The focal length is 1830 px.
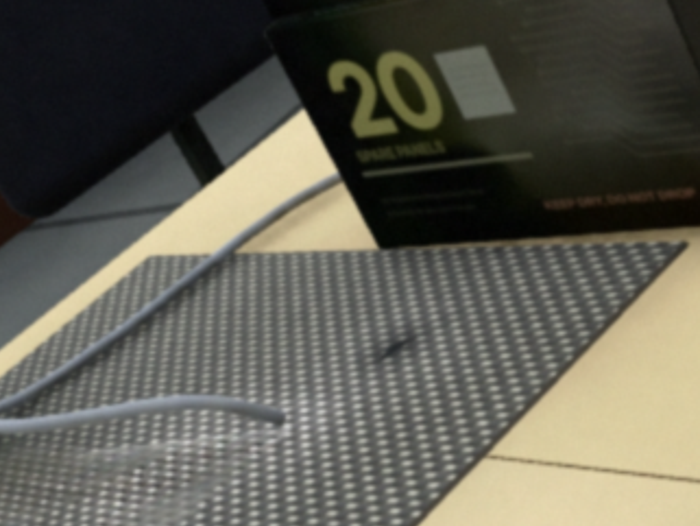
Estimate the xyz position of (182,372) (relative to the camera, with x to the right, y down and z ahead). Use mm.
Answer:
(-64, 42, 698)

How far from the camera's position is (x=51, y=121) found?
4.843ft

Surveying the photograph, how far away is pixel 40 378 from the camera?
766mm

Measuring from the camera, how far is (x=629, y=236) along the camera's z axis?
619 mm

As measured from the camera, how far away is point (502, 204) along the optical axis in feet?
2.135

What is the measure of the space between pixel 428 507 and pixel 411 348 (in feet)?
0.350

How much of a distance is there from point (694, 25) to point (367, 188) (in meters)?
0.175

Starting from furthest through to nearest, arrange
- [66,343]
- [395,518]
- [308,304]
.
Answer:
[66,343] > [308,304] > [395,518]

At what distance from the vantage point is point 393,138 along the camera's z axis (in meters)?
0.667

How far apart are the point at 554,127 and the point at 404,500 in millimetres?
150

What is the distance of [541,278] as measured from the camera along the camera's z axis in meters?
0.618

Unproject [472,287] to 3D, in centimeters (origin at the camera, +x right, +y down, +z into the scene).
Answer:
(4.3, 0.8, 63.9)

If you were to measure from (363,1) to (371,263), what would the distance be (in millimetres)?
110

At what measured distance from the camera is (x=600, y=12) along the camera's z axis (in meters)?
0.567

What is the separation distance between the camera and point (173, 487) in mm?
611

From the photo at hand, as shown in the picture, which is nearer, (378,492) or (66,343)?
(378,492)
